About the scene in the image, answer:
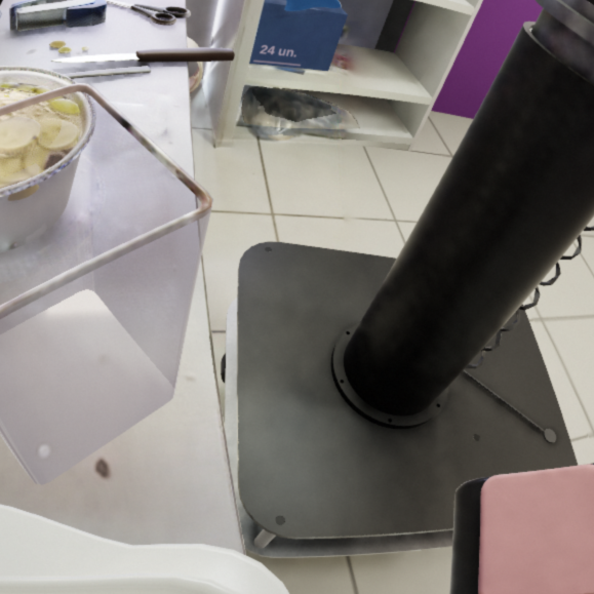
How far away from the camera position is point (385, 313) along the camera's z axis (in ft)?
2.223

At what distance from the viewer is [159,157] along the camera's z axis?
0.172 metres

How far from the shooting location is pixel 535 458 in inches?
31.34

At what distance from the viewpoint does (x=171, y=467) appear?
0.236 meters

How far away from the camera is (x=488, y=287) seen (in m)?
0.545

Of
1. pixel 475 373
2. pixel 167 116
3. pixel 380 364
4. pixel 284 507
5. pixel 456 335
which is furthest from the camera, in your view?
pixel 475 373

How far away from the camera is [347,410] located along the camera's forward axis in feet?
2.542

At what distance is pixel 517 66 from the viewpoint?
417 mm

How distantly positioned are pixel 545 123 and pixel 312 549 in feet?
2.257

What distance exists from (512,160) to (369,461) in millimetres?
472

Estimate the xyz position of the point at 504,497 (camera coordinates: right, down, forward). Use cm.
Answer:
(3.2, 3.2, 7.4)

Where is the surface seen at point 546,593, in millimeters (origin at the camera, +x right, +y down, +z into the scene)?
(35, 43, 61)

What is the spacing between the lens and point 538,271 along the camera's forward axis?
525 millimetres

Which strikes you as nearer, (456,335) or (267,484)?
(456,335)

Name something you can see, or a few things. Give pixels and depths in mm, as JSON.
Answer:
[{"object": "small knife", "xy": [158, 54], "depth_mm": 450}, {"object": "clear bin", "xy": [24, 300], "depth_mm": 123}]

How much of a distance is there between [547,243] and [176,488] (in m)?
0.428

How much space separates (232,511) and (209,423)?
0.047m
